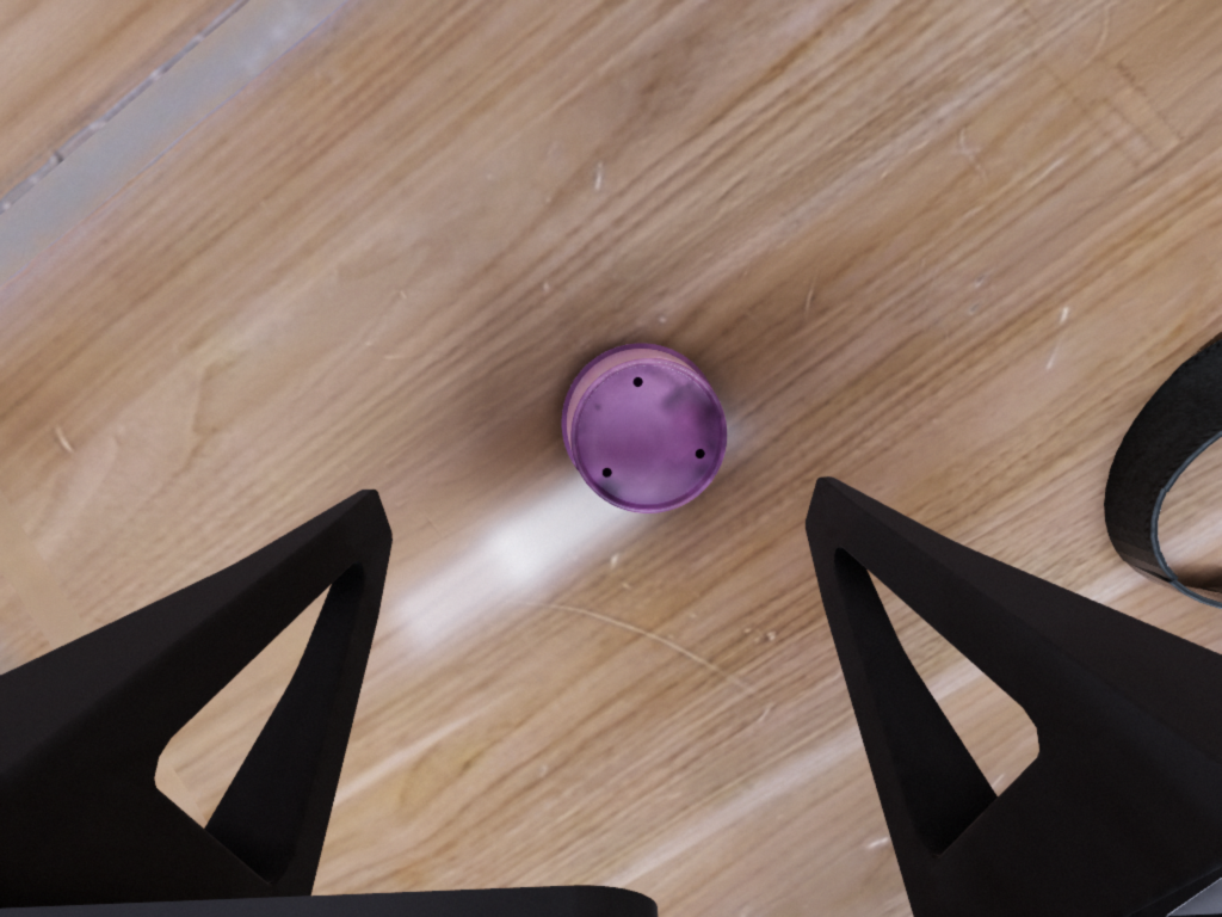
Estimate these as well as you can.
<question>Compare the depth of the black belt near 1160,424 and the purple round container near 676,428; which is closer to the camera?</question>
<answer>purple round container</answer>
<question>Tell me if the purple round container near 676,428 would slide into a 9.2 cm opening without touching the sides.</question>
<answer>Yes</answer>
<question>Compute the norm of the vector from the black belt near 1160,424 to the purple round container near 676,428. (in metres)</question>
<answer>0.189</answer>
